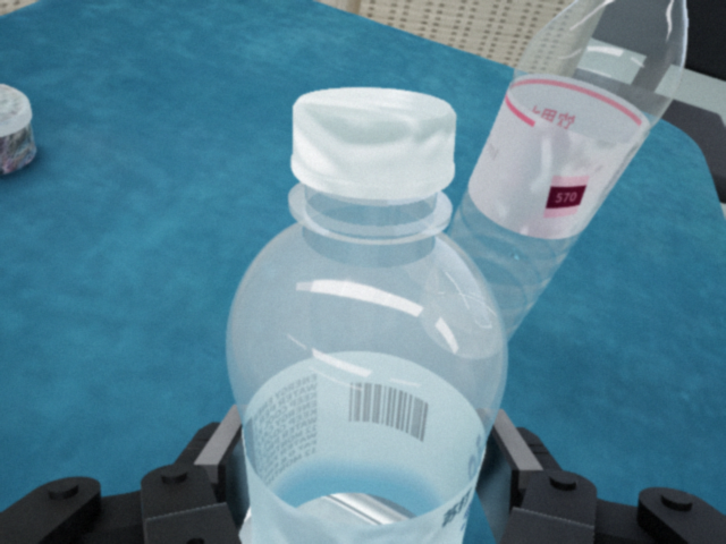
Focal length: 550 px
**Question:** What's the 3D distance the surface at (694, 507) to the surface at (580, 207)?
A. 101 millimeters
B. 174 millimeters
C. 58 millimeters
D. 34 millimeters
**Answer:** B

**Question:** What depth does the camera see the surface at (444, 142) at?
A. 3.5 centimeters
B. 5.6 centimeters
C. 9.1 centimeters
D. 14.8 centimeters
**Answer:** C

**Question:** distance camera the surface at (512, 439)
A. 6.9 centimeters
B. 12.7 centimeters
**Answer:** B

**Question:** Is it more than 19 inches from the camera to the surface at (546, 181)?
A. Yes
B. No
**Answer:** B

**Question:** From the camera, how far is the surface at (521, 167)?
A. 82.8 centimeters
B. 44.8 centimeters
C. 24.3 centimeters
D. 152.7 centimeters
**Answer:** C

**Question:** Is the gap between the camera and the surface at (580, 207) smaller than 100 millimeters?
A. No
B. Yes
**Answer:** A

